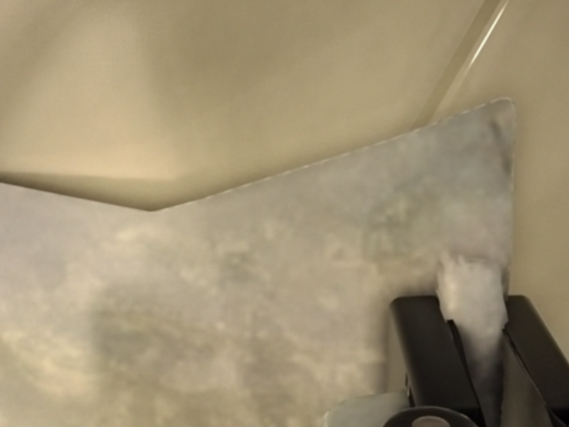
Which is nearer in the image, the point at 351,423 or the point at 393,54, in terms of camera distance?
the point at 351,423

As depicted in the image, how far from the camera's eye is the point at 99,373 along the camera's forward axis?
19.2cm

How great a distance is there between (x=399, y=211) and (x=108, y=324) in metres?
0.054

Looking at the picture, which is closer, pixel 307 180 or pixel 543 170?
pixel 307 180

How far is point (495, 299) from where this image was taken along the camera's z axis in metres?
0.161

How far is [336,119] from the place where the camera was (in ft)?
0.666

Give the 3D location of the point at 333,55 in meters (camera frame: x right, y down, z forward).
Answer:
(0.008, -0.027, 0.199)

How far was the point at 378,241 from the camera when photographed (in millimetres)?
169

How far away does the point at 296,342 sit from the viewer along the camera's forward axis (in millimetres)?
180

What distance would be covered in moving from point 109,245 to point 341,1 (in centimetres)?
5.7

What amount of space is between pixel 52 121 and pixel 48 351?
0.129ft

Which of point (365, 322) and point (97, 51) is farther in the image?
point (97, 51)

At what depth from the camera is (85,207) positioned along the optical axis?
188 mm

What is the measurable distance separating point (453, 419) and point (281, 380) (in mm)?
55

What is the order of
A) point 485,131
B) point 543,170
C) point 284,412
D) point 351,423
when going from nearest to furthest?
point 351,423
point 485,131
point 284,412
point 543,170

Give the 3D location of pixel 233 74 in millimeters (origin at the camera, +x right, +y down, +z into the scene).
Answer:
(-9, -24, 199)

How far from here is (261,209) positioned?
17.5cm

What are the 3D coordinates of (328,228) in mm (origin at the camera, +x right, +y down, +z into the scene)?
(7, 2, 172)

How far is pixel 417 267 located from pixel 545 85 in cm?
5.3

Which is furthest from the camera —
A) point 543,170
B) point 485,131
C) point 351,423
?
point 543,170

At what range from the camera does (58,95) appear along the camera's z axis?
198mm

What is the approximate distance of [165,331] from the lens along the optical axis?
18.8 cm

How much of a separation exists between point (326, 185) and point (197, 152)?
1.58 inches
